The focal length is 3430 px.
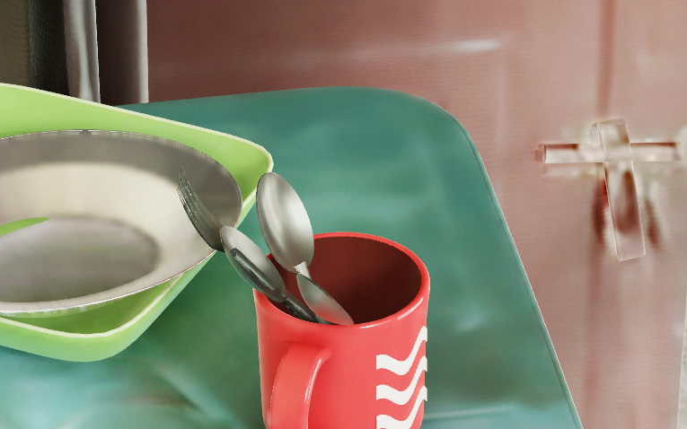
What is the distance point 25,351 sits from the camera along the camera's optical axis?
1.761 m

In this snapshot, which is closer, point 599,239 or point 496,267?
point 496,267

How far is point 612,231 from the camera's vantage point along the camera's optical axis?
2.533 metres

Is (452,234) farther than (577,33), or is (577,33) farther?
(577,33)

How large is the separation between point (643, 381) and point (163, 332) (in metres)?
0.873

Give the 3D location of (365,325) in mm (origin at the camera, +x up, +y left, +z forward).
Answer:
(-53, -10, 1647)

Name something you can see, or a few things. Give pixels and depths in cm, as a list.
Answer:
- metal spoon (311, 294): 161.5 cm
- metal fork (212, 237): 166.2 cm

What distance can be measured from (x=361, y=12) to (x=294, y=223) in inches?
28.16

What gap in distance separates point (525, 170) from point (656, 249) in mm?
128

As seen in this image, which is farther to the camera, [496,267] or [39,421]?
[496,267]

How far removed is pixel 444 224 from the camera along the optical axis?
1.890 m

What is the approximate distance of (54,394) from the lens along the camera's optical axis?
5.769ft

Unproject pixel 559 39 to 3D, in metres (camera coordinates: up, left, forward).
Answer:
(0.124, -0.154, 2.435)

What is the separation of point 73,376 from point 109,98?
1.866 feet

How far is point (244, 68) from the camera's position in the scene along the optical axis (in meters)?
2.408

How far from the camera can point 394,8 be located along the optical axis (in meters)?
2.400

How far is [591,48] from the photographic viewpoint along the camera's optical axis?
244.3 cm

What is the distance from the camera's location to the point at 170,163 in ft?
6.188
